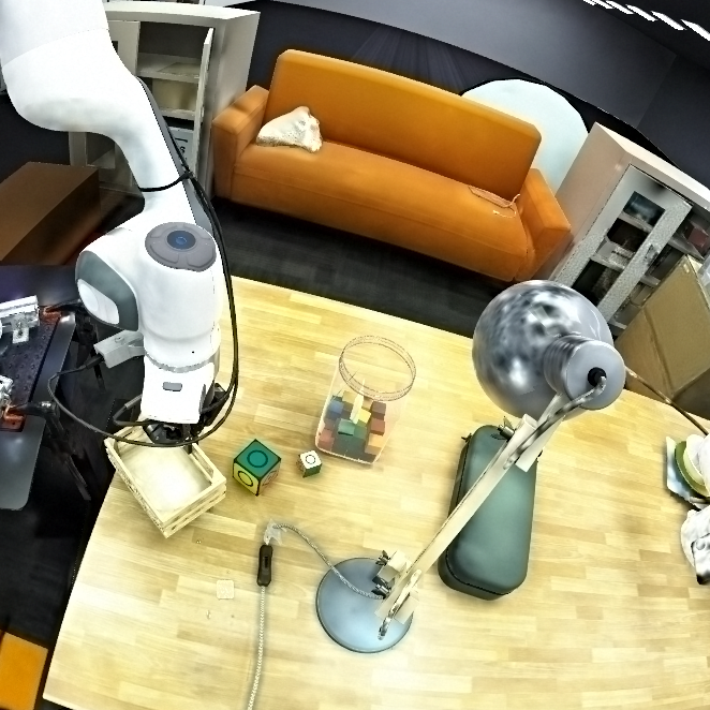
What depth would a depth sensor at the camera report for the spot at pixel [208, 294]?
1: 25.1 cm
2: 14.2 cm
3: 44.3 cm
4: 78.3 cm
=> 3: 44.3 cm
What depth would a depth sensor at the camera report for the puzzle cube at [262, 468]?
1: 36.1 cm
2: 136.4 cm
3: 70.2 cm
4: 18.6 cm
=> 3: 70.2 cm
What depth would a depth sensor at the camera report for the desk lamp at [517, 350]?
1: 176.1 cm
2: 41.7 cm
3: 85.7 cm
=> 2: 41.7 cm
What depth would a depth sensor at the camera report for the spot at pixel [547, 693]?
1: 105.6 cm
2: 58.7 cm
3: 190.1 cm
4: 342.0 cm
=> 2: 58.7 cm
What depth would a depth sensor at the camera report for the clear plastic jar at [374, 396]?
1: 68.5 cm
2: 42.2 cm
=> 1: 68.5 cm
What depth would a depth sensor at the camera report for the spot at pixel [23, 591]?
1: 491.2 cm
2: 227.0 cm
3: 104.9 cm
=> 3: 104.9 cm
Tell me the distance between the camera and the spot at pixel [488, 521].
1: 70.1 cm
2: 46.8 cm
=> 1: 70.1 cm
